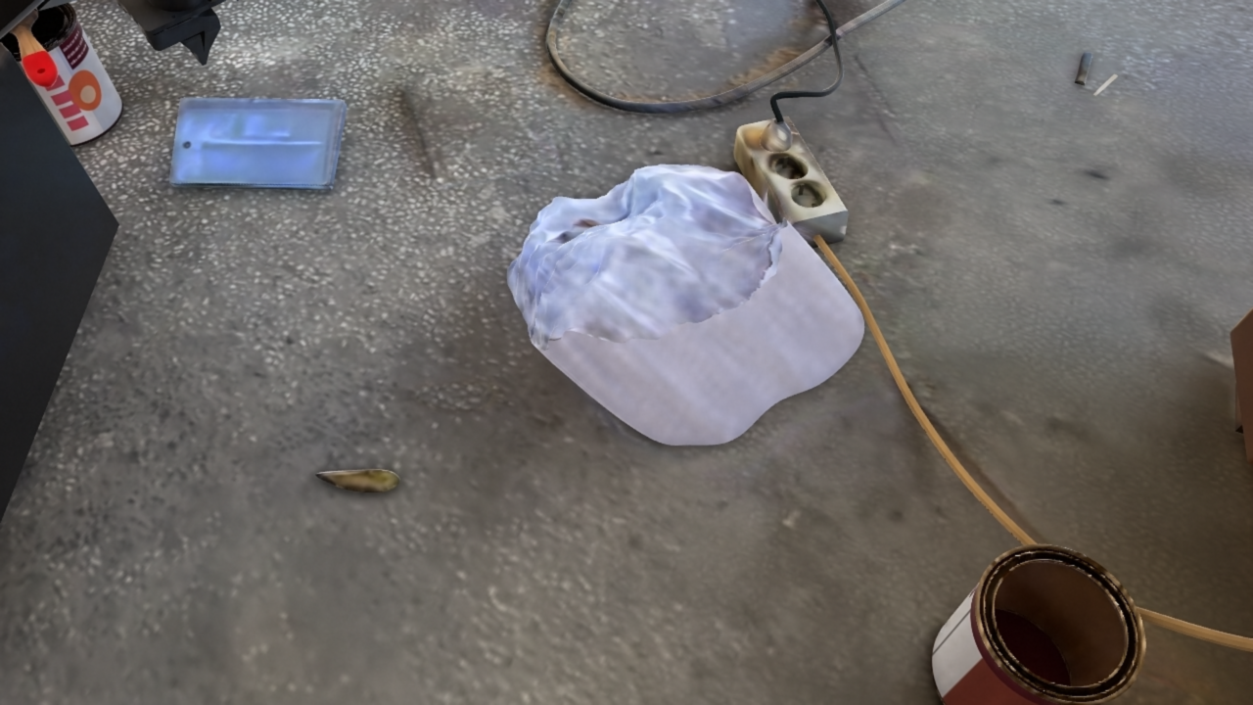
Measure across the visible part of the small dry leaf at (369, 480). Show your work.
Real size ≈ 6.8 cm
Endpoints: (322, 480), (400, 480)
Apparent size = 400 - 322 = 78 px
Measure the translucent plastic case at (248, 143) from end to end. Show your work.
Real size ≈ 18.2 cm
Endpoints: (174, 142), (340, 145)
Apparent size = √((340 - 174)² + (145 - 142)²) = 166 px
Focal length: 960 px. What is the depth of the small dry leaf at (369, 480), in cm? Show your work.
Distance = focal length × real size / apparent size = 960 × 6.8 / 78 = 83.7 cm
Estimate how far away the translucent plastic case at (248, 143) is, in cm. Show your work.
Distance = focal length × real size / apparent size = 960 × 18.2 / 166 = 105.3 cm
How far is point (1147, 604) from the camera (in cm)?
77.4
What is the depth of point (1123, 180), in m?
1.048
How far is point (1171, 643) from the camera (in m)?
0.756
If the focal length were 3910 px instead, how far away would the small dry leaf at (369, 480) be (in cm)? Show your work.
Distance = focal length × real size / apparent size = 3910 × 6.8 / 78 = 340.9 cm
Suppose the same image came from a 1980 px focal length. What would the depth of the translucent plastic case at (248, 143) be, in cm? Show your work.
Distance = focal length × real size / apparent size = 1980 × 18.2 / 166 = 217.1 cm
